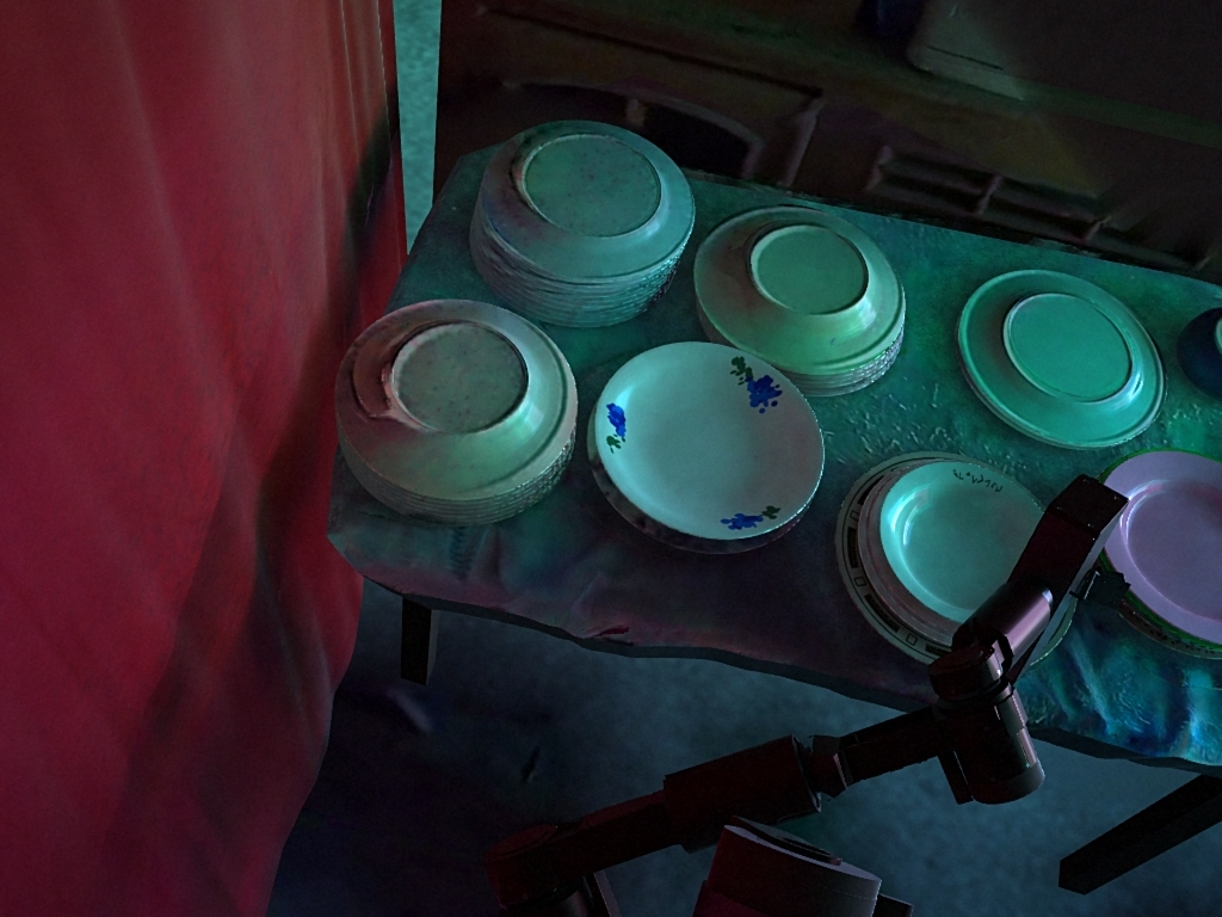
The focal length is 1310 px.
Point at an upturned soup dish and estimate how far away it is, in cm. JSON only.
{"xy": [412, 388], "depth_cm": 128.0}
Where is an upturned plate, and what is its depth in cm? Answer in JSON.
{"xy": [1042, 354], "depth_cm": 147.5}
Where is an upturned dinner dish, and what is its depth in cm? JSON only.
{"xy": [613, 208], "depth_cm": 142.9}
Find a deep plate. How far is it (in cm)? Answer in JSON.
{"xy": [887, 599], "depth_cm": 127.1}
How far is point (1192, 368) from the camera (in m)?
1.522
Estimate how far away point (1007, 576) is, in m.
1.319
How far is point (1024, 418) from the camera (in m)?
1.446
